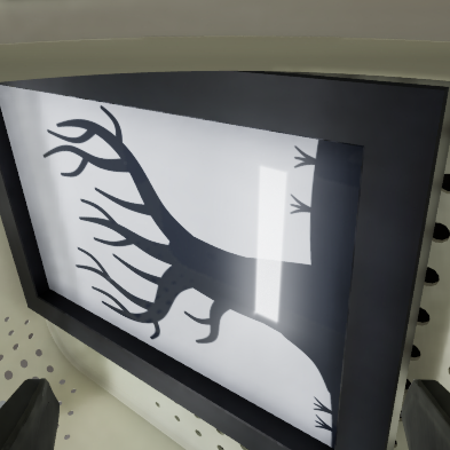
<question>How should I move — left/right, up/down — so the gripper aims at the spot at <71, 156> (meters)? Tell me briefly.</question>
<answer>Move the gripper 0.063m to the left and 0.004m up.</answer>
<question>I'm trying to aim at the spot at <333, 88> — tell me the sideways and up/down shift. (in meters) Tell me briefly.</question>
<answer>Jog 0.023m to the right and 0.059m up.</answer>
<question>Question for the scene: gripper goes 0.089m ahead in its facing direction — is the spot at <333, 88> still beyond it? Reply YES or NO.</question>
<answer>NO</answer>
